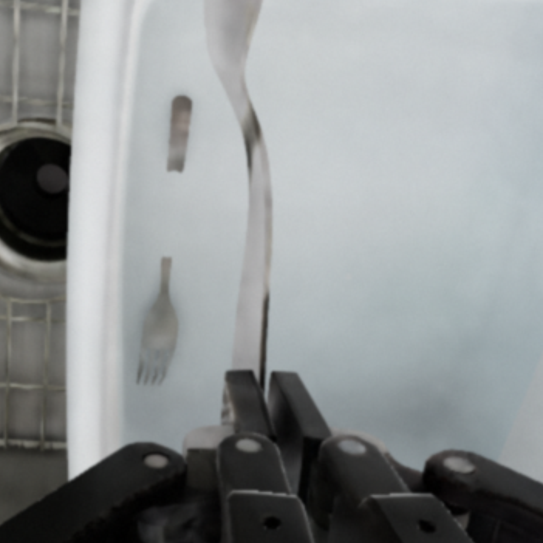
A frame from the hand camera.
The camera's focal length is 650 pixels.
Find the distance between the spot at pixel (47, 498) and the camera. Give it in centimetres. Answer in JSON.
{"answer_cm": 9.8}

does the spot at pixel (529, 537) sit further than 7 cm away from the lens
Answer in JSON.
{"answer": true}

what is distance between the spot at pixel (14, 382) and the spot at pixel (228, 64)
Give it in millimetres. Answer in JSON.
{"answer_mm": 373}

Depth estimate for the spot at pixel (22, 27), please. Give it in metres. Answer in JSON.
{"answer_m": 0.398}

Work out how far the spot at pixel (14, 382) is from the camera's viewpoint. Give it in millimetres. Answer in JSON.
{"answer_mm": 470}

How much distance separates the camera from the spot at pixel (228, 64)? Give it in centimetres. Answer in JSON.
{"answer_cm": 17.6}

